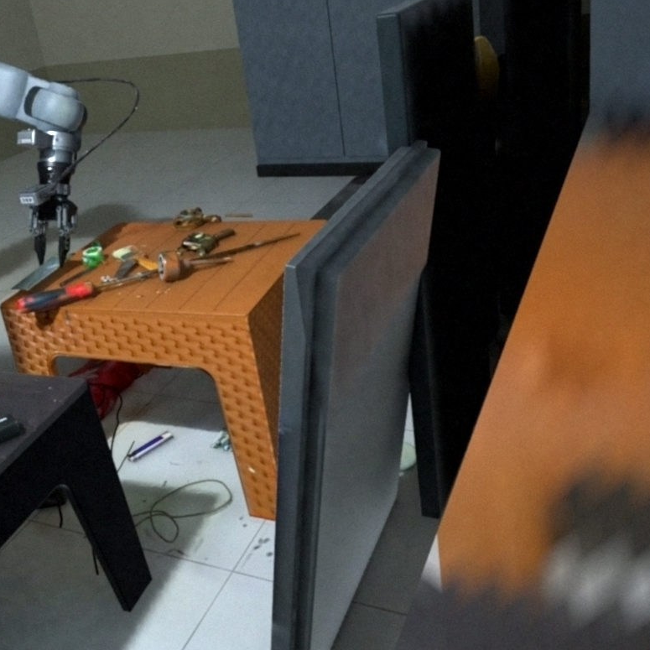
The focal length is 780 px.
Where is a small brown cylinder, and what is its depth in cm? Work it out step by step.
Pixel: (166, 273)
Opposite edges: (157, 266), (231, 260)
Apparent span = √((231 - 157)² + (266 - 260)²) = 74 px
Physical span ≈ 13.3 cm
Distance = focal length × physical span / apparent span = 780 × 13.3 / 74 = 140.2 cm
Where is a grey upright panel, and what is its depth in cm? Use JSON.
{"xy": [370, 267], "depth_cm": 82.8}
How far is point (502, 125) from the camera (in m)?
1.69
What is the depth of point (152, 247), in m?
1.56
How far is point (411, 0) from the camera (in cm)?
108.3
